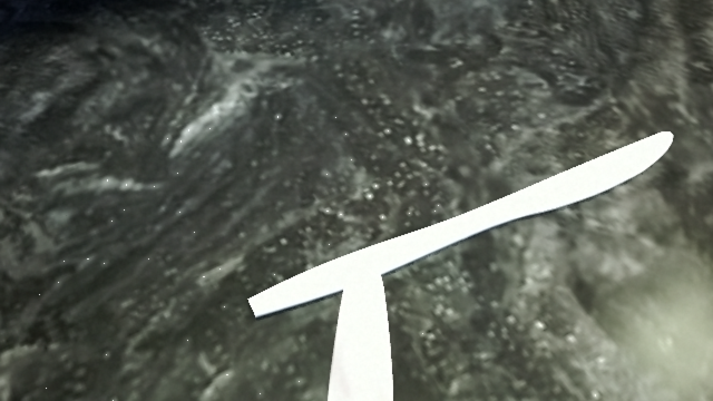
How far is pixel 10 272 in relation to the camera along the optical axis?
301 millimetres

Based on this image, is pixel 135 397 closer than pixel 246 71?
Yes

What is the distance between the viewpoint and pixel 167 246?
30.9 centimetres

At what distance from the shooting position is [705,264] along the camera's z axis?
1.003ft

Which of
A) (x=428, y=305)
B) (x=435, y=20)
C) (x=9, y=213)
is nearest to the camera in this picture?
(x=428, y=305)

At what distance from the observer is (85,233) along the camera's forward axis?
31.2 centimetres

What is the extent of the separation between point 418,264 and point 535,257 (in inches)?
1.74

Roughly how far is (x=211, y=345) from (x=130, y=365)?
0.028 metres

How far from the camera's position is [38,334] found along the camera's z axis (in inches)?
11.24

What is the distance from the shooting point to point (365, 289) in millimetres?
187

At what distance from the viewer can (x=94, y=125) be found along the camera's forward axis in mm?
346

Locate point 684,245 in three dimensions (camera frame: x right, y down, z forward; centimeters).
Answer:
(12.5, 1.7, 31.1)

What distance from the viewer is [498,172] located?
332 millimetres

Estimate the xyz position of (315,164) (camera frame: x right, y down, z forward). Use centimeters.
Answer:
(-1.7, -1.5, 33.4)

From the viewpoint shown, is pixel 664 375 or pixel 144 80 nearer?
pixel 664 375

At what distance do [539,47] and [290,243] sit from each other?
15.6 cm
